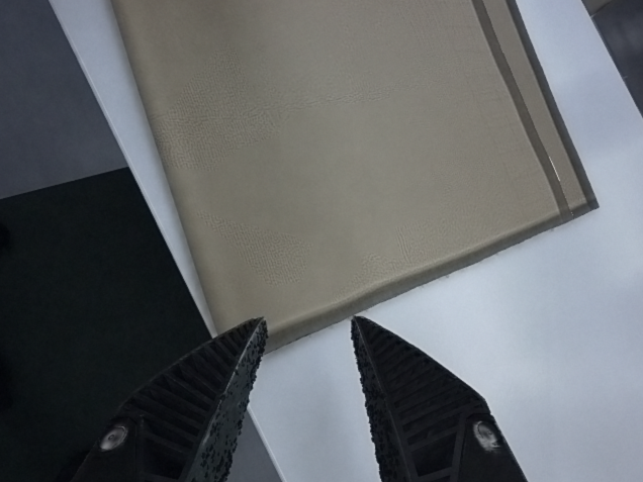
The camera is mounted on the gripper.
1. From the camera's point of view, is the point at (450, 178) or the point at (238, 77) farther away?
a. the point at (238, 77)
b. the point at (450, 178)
b
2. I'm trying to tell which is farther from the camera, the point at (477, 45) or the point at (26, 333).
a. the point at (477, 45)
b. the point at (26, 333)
b
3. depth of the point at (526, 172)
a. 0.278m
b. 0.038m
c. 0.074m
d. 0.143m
a
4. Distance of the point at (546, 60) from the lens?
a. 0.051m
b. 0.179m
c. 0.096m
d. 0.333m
d
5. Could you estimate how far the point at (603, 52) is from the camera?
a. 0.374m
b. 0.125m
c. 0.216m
a
